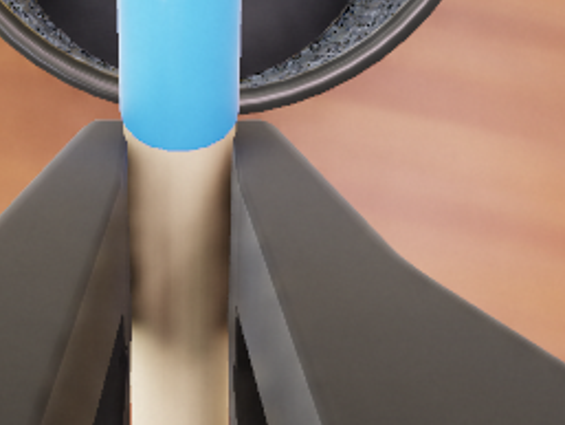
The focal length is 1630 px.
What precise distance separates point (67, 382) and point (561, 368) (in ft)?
0.07

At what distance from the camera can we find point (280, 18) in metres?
0.34

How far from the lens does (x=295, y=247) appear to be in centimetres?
8.7

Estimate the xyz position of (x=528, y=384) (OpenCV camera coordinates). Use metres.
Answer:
(0.010, 0.007, 0.069)

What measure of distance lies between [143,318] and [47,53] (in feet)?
0.44

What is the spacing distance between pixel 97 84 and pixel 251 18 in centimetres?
10.0

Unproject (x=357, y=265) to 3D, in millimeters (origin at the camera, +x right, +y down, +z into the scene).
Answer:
(4, 3, 84)

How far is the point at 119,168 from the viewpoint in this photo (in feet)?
0.34

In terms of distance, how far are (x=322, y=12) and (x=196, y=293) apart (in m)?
0.23

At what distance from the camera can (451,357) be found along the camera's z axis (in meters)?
0.07

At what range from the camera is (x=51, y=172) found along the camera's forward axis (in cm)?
10.1

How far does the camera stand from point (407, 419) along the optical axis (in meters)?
0.07

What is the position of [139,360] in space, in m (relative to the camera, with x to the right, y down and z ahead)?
(-0.011, 0.011, 0.124)

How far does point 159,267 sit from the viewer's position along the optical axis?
0.379 feet

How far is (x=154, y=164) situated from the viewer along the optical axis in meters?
0.11

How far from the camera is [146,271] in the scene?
11.6cm

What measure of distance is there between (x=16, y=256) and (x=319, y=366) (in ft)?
0.07
